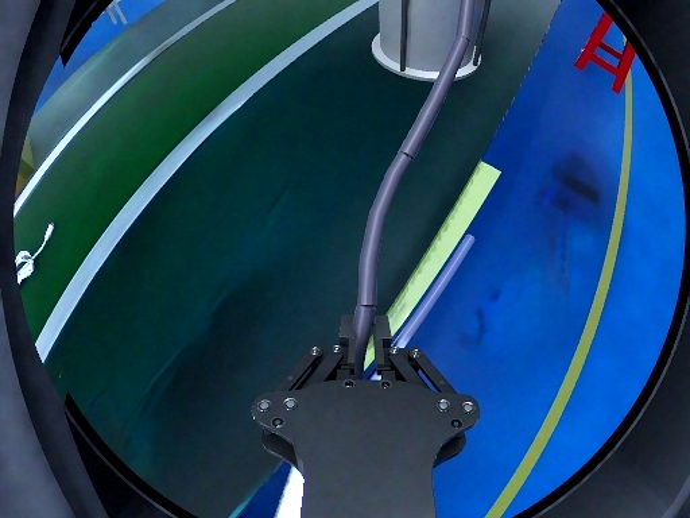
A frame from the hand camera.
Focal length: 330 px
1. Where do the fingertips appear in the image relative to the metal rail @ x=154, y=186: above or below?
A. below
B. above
A. below
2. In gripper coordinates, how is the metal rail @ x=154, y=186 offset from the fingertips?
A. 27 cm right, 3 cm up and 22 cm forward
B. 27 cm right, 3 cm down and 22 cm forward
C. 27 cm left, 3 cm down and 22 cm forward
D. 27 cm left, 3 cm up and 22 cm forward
D. 27 cm left, 3 cm up and 22 cm forward
